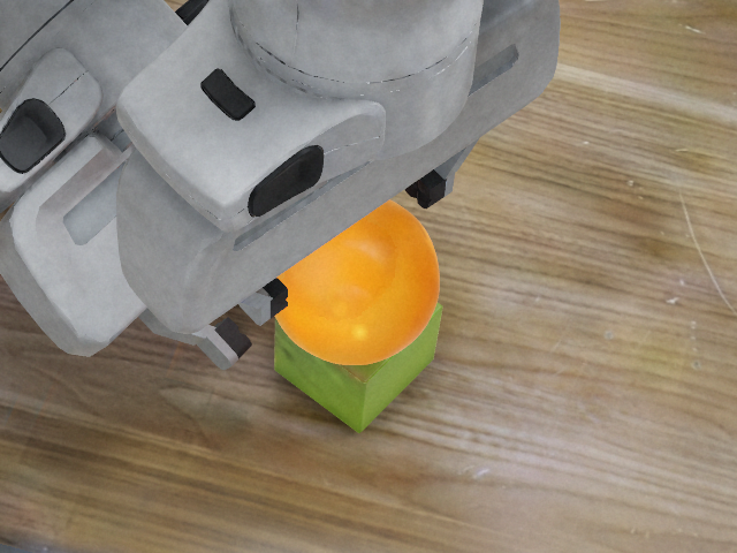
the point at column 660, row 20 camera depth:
97.9 centimeters
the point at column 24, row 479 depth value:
81.9 centimeters
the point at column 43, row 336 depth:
85.9 centimeters
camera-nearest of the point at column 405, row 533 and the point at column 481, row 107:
the point at column 481, row 107
